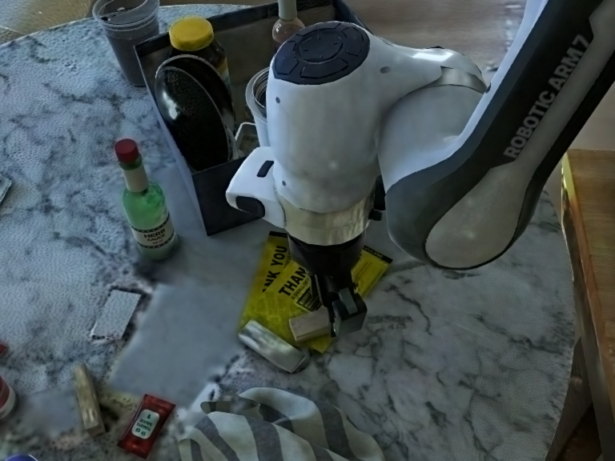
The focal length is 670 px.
What's the camera depth reading for the wooden block located at (300, 333)? Use millimetres.

740 millimeters

Estimate the camera's range to the spot at pixel (520, 238). Use millimetres.

837 millimeters

Of the green bottle located at (156, 240) and the small red packet located at (130, 441), which one is farther from the camera?

the green bottle

I'm trying to figure out if the spot at pixel (510, 325) or the spot at pixel (538, 70) is closer to the camera. Which?

the spot at pixel (538, 70)

